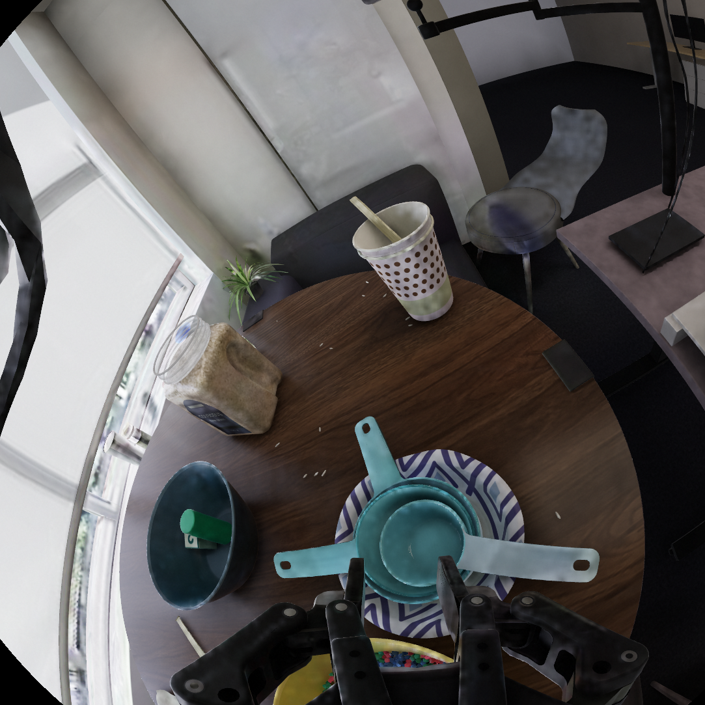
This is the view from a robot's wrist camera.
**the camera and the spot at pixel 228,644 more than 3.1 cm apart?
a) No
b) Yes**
b

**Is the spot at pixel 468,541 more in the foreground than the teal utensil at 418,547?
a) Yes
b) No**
a

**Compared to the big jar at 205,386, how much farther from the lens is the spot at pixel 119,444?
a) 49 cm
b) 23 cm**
a

